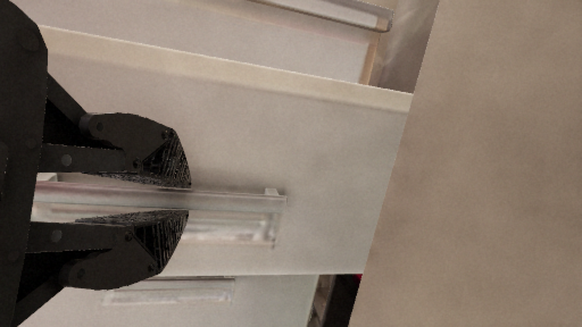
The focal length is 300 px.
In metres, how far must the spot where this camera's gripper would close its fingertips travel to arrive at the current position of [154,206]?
0.020

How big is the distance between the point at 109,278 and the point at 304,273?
163mm

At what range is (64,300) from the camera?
357 mm

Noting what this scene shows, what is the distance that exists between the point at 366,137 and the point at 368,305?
12.7 centimetres

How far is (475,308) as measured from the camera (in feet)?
0.273

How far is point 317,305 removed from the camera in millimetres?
1053

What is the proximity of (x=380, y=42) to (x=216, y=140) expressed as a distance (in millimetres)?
854

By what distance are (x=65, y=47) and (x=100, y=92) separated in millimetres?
27

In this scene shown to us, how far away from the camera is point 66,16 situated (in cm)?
28.4

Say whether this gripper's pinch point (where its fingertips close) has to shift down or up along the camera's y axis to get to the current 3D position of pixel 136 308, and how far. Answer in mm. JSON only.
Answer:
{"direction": "down", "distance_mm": 160}

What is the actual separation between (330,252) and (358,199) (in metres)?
0.050

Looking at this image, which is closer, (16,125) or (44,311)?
(16,125)

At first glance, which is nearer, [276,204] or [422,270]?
[422,270]

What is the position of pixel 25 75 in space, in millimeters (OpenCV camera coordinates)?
(-56, -19, 64)

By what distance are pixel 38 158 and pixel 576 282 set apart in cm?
11.9

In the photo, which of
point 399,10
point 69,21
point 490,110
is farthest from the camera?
point 399,10

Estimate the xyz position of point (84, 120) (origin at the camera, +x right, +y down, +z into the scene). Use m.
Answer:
(-0.068, -0.014, 0.099)

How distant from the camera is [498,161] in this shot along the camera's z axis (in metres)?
0.080

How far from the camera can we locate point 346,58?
0.361 metres

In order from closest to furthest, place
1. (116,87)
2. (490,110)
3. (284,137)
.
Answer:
(490,110) < (116,87) < (284,137)

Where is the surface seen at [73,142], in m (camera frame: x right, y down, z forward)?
(-0.075, -0.007, 0.104)

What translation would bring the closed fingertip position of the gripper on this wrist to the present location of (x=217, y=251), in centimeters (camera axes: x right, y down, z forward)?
(1.6, 4.1, 2.7)

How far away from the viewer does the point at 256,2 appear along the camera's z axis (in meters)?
0.319

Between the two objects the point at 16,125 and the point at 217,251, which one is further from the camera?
the point at 217,251

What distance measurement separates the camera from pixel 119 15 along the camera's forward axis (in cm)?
29.4

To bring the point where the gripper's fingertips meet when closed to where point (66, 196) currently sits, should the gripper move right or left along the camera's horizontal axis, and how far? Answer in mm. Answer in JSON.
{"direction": "left", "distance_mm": 53}

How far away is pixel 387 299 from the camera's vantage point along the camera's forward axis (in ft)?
0.379
